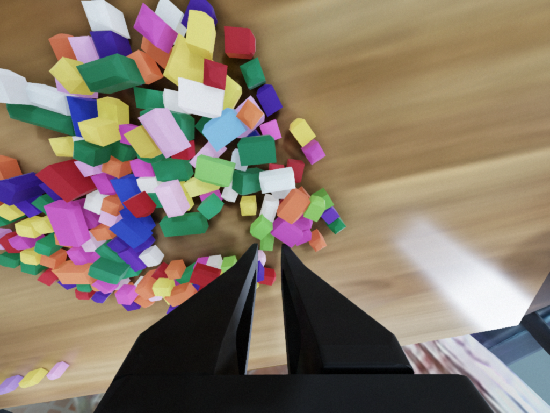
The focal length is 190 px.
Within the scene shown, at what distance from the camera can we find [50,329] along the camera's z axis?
0.539ft

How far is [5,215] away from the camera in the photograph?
0.331ft

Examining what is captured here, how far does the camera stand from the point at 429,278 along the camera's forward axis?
0.487 ft

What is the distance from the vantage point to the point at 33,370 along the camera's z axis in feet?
0.626

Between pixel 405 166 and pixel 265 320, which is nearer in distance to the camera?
pixel 405 166

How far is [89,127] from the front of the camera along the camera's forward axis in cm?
7.6

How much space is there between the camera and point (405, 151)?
0.340 feet

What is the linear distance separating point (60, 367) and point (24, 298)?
9.2 centimetres

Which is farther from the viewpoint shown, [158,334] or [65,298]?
[65,298]

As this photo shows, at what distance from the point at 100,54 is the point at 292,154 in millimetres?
87

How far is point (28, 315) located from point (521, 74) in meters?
0.356

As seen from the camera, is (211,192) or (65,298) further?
(65,298)

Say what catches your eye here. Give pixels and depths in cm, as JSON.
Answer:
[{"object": "loose white brick", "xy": [196, 95], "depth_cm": 7.3}, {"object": "loose yellow brick", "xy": [95, 126], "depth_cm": 7.7}, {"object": "loose orange brick", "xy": [81, 271], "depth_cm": 11.2}, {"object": "loose sky brick", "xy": [227, 125], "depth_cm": 8.0}, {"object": "loose green brick", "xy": [256, 153], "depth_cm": 8.4}]

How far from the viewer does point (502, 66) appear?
8.7 cm

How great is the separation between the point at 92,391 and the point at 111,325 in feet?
0.453

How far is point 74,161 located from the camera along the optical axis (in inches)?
3.65

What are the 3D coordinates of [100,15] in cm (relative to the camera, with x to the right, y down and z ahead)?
(-6.1, -6.7, 6.7)

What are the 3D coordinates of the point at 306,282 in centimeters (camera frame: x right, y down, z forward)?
(1.1, 2.7, 6.7)
